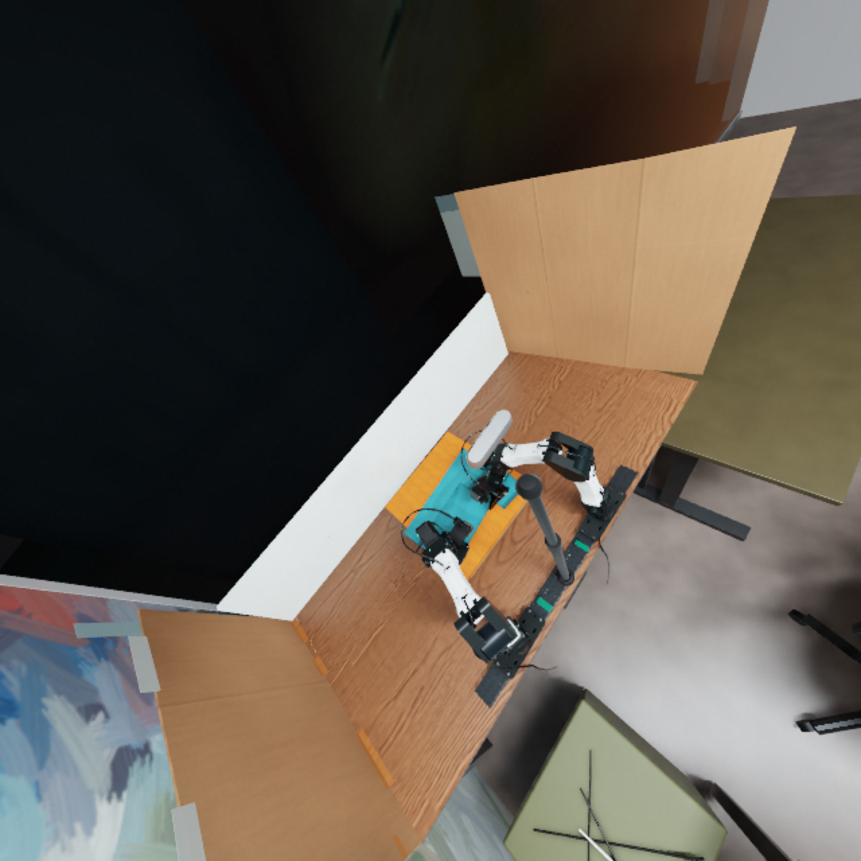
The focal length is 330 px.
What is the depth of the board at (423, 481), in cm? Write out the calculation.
Physical size ≈ 43.3 cm
Endpoints: (395, 517), (458, 438)
Apparent size = sqrt((458 - 395)^2 + (517 - 438)^2) = 101 px
Distance from the camera = focal length * physical size / apparent size = 330 * 43.3 / 101 = 141.5 cm
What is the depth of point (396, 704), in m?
1.101
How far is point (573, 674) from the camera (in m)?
1.530
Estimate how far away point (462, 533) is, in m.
1.063
